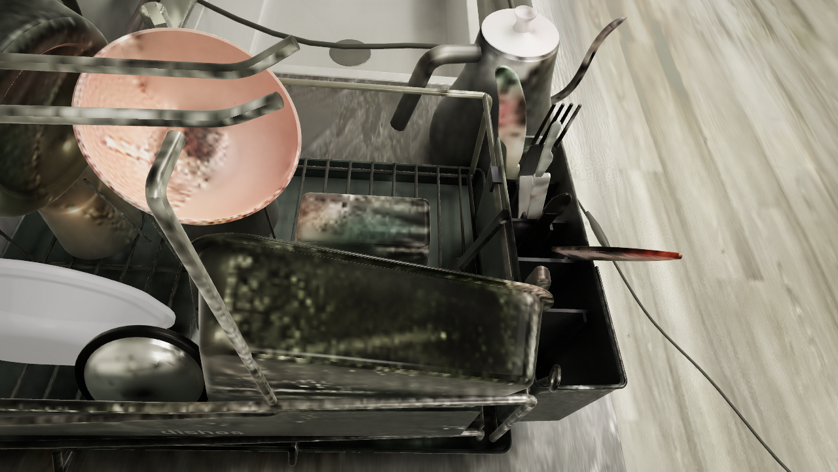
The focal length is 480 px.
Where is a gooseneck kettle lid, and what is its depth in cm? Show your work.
Position in the image: (509, 24)
Endpoints: (515, 8), (525, 56)
Apparent size = sqrt((525 - 515)**2 + (56 - 8)**2) = 49 px
Actual size ~ 4.7 cm
Distance from the camera = focal length * actual size / apparent size = 480 * 4.7 / 49 = 46.0 cm
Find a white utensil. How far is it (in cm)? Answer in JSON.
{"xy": [538, 181], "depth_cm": 32.2}
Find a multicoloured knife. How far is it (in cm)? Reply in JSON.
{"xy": [513, 122], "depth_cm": 33.3}
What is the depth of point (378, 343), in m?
0.223
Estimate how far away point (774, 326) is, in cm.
148.3
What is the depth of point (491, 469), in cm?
40.7
